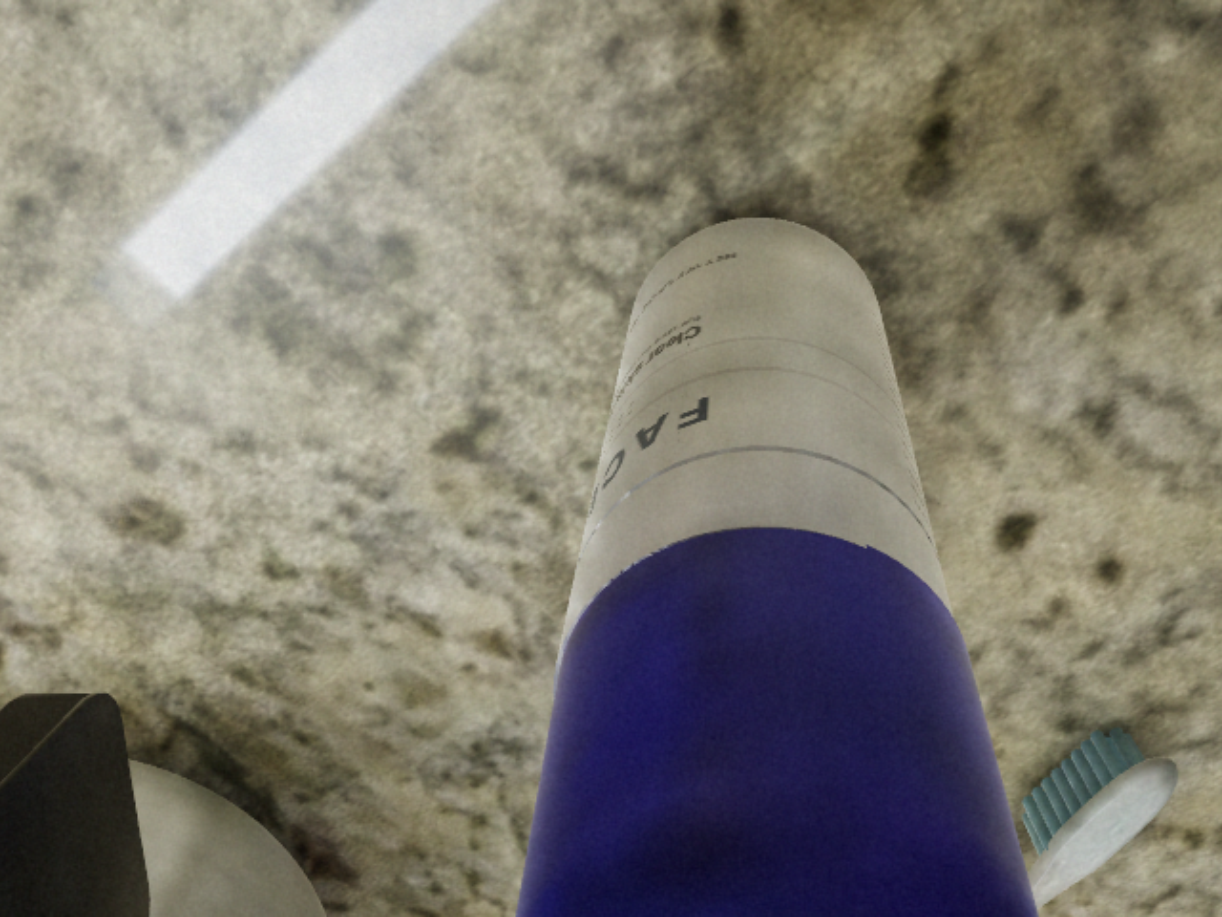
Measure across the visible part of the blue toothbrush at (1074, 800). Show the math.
True size ≈ 1.7 cm
Edges: (1050, 774), (1119, 850)
Size in the image = √((1119 − 1050)² + (850 − 774)²) = 103 px
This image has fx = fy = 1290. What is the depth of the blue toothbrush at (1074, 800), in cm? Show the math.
Depth = focal length × true size ÷ size in the image = 1290 × 1.7 ÷ 103 = 21.3 cm
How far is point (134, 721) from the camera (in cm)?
21.9
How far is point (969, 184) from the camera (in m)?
0.18
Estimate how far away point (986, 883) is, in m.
0.08
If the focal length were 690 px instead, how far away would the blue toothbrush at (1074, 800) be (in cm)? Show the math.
Depth = focal length × true size ÷ size in the image = 690 × 1.7 ÷ 103 = 11.4 cm
